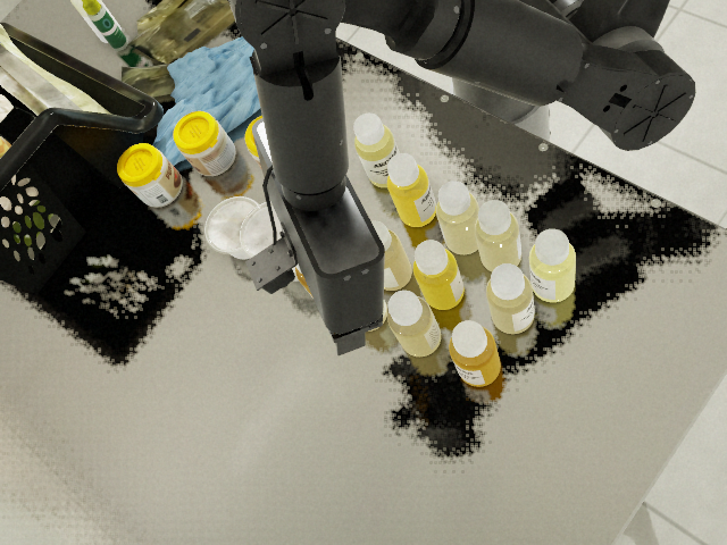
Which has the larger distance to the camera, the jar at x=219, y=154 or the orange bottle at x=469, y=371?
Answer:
jar
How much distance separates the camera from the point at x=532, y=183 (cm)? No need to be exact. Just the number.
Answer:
80
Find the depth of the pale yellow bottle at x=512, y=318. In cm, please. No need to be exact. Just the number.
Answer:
69
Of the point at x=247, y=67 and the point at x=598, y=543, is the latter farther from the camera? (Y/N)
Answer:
N
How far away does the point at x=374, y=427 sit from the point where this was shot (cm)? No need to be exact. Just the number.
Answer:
73
